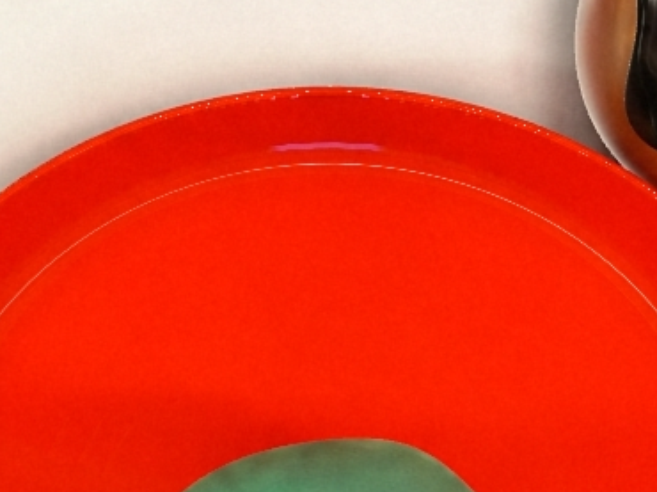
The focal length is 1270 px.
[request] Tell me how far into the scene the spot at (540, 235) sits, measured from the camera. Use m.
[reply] 0.223 m
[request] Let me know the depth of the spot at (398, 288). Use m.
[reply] 0.225 m
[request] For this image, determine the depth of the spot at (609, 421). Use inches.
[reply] 9.1 in
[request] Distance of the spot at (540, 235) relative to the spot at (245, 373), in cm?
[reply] 5.8 cm
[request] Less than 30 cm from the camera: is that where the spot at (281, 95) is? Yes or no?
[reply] yes
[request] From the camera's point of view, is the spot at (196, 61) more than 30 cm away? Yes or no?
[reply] no
